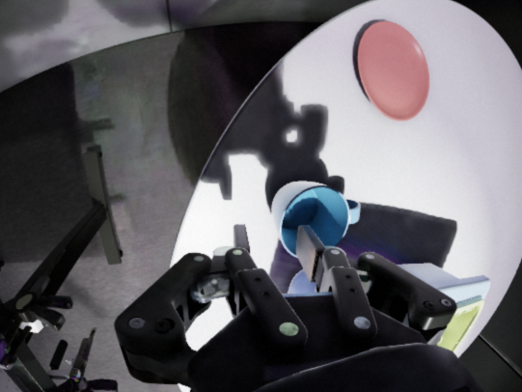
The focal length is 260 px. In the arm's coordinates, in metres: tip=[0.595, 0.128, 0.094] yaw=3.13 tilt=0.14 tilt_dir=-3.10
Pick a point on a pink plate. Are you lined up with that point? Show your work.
Pink plate: pixel (387, 72)
Going straight down, the gripper lands at: (253, 212)
Offset right in the image ≈ 0.122 m
Offset up in the image ≈ 0.135 m
Image right, in the arm's axes = (cos(yaw), sin(yaw)) = (cos(3.13), sin(3.13)) = (-1.000, 0.012)
Image up, in the arm's axes = (-sin(yaw), cos(yaw)) = (-0.012, -1.000)
Move = offset right * image right + offset up * image up = 0.122 * (-1.000, 0.012) + 0.135 * (-0.012, -1.000) = (-0.124, -0.134) m
New position = tip + move = (0.595, 0.128) + (-0.124, -0.134) = (0.471, -0.006) m
Length of the move = sqrt((-0.124)^2 + (-0.134)^2) = 0.183 m
Lined up (within 0.02 m)? 0.183 >= 0.02, so no
